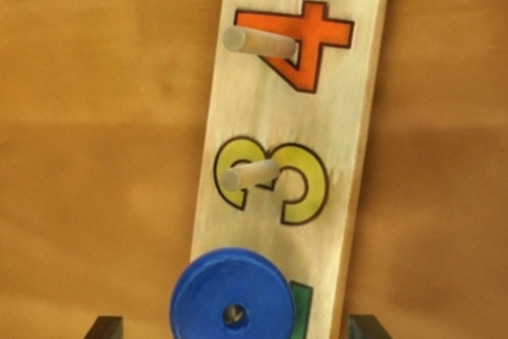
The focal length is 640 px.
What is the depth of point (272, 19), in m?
0.209
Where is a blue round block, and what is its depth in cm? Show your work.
Position in the image: (228, 275)
Edges: (168, 313), (295, 313)
Size in the image = 295 - 168 = 127 px
Actual size ≈ 3.8 cm
Depth = focal length · actual size / size in the image = 640 · 3.8 / 127 = 19.1 cm
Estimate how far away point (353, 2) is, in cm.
19.6
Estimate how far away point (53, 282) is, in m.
0.272
